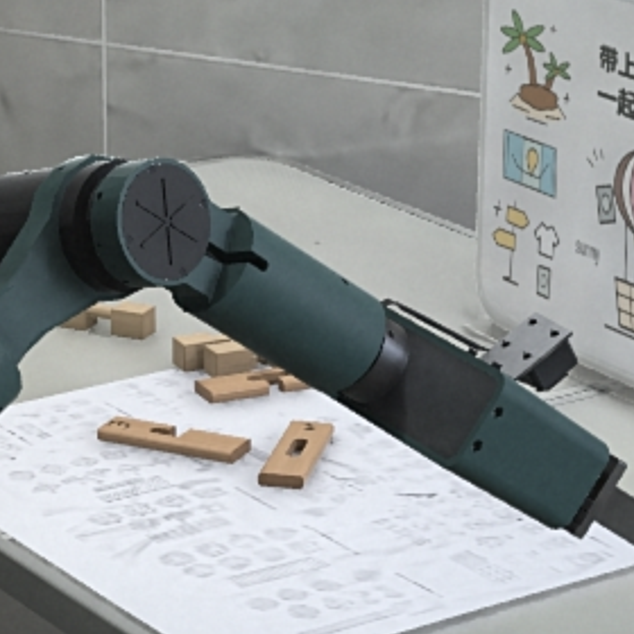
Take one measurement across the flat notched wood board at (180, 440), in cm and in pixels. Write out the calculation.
Actual size: about 9.6 cm
Opposite edges: (100, 426), (248, 452)
Apparent size = sqrt((248 - 100)^2 + (452 - 426)^2) = 150 px
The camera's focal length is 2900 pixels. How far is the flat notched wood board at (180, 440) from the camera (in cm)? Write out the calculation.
Depth = focal length * actual size / apparent size = 2900 * 9.6 / 150 = 185.6 cm
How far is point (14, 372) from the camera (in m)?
1.126
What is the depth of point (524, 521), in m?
1.668
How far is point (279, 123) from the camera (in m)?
2.407
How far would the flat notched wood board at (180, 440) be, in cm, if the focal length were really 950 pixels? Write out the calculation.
Depth = focal length * actual size / apparent size = 950 * 9.6 / 150 = 60.8 cm
